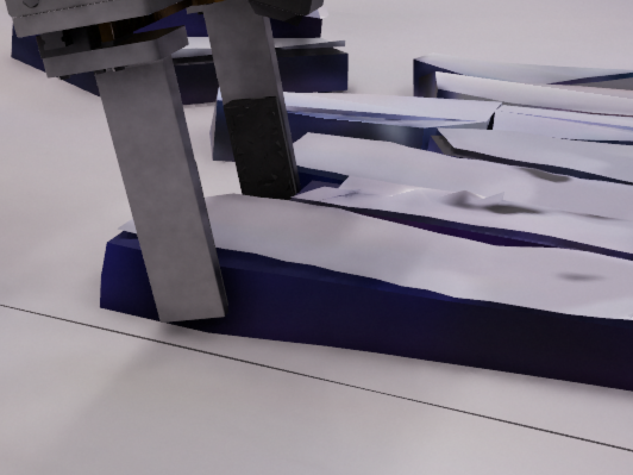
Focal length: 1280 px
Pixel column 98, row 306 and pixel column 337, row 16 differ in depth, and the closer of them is pixel column 98, row 306.
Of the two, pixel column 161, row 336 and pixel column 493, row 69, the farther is pixel column 493, row 69.
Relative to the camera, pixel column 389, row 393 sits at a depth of 0.396 metres.
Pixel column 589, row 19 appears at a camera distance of 1.074 metres.
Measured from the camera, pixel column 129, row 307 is 0.438 metres away.
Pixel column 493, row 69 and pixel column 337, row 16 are 0.289 metres apart.
